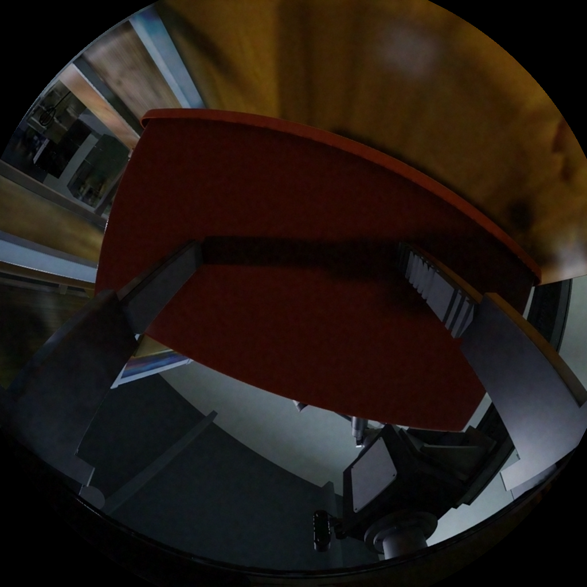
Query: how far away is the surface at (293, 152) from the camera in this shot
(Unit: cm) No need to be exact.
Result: 10 cm
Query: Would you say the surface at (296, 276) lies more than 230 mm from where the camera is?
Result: no
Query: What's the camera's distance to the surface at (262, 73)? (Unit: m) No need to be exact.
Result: 0.15 m
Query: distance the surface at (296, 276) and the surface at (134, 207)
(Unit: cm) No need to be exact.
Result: 10 cm
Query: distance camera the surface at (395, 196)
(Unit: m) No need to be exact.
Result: 0.10 m
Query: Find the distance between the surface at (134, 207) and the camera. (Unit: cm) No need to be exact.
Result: 10 cm
